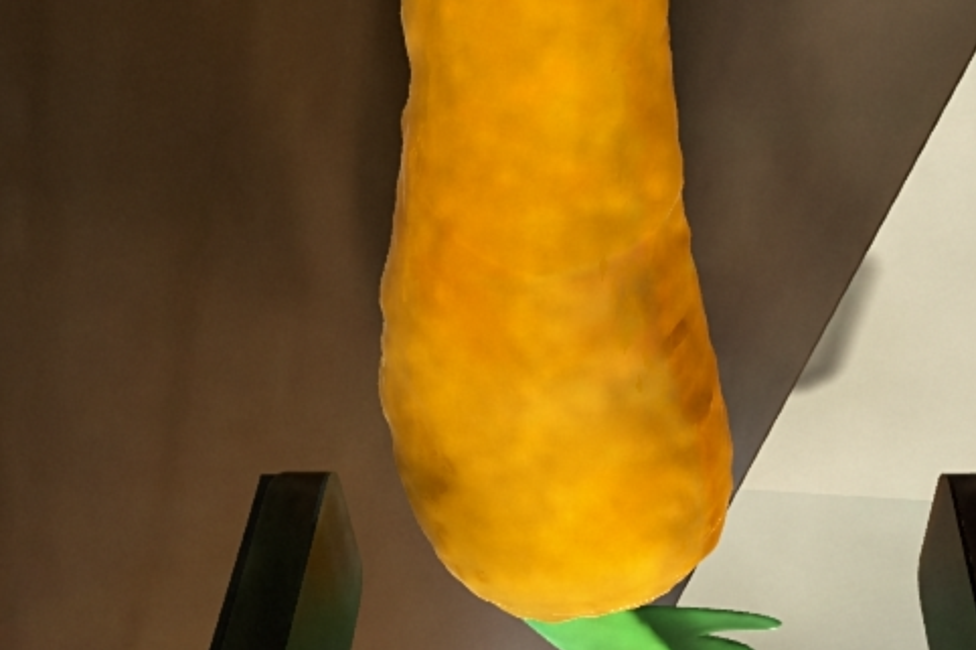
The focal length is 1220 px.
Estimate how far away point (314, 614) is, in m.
0.120
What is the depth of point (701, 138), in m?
0.142
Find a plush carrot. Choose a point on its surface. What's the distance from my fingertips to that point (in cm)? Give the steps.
Where the fingertips would meet: pixel (638, 477), depth ~ 13.9 cm
Plush carrot: pixel (507, 132), depth ~ 11.0 cm
Ahead = object depth - fingertip depth = 11.0 - 13.9 = -2.9 cm
Right of the fingertips ~ -1.2 cm
Down from the fingertips ~ -3.5 cm
Distance = sqrt(ahead**2 + right**2 + down**2) = sqrt((-2.9)**2 + (-1.2)**2 + (-3.5)**2) = 4.7 cm
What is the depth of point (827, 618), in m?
1.551
